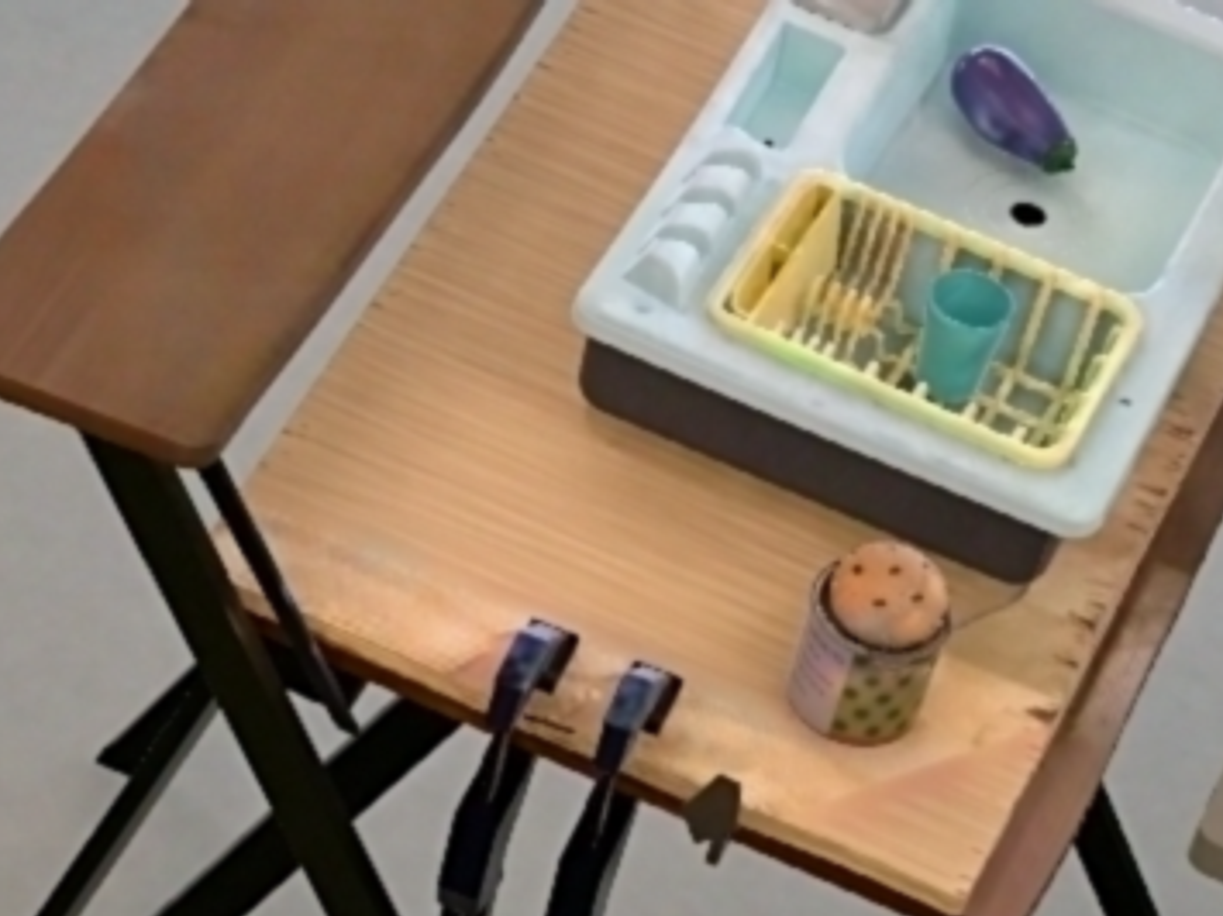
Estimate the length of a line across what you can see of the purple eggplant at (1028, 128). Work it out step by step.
Physical span ≈ 8.2 cm
Edges: (957, 57), (1071, 170)
Span in pixels = √((1071 - 957)² + (170 - 57)²) = 161 px
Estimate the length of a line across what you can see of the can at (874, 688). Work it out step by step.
Physical span ≈ 6.1 cm
Edges: (792, 663), (922, 704)
Span in pixels = √((922 - 792)² + (704 - 663)²) = 136 px
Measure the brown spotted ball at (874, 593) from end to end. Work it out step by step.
Physical span ≈ 5.2 cm
Edges: (830, 587), (946, 604)
Span in pixels = √((946 - 830)² + (604 - 587)²) = 117 px
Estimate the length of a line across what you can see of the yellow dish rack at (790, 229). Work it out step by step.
Physical span ≈ 18.4 cm
Edges: (744, 239), (1105, 393)
Span in pixels = √((1105 - 744)² + (393 - 239)²) = 392 px
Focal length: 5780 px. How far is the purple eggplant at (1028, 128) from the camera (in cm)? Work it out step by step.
Distance from the camera = focal length × physical span / span in pixels = 5780 × 8.2 / 161 = 294.4 cm
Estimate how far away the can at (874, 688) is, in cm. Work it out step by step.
Distance from the camera = focal length × physical span / span in pixels = 5780 × 6.1 / 136 = 259.2 cm
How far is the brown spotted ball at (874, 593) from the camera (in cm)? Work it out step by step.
Distance from the camera = focal length × physical span / span in pixels = 5780 × 5.2 / 117 = 256.9 cm
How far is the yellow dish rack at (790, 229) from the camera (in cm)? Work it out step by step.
Distance from the camera = focal length × physical span / span in pixels = 5780 × 18.4 / 392 = 271.3 cm
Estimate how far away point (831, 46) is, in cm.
284.5
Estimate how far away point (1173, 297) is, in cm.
274.8
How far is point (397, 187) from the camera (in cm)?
269.2
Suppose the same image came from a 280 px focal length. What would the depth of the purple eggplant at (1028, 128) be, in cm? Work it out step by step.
Distance from the camera = focal length × physical span / span in pixels = 280 × 8.2 / 161 = 14.3 cm
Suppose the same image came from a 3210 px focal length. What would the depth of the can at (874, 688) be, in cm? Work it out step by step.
Distance from the camera = focal length × physical span / span in pixels = 3210 × 6.1 / 136 = 144.0 cm
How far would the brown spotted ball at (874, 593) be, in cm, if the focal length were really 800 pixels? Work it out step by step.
Distance from the camera = focal length × physical span / span in pixels = 800 × 5.2 / 117 = 35.6 cm
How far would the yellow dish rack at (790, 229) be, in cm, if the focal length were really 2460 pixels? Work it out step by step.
Distance from the camera = focal length × physical span / span in pixels = 2460 × 18.4 / 392 = 115.5 cm
